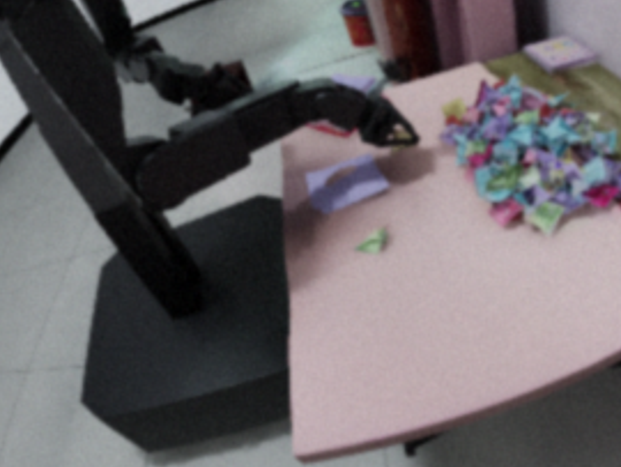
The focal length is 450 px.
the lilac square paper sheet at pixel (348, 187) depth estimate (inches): 32.5
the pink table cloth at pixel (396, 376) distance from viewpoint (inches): 21.0
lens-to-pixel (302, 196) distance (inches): 33.5
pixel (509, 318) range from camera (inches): 21.1
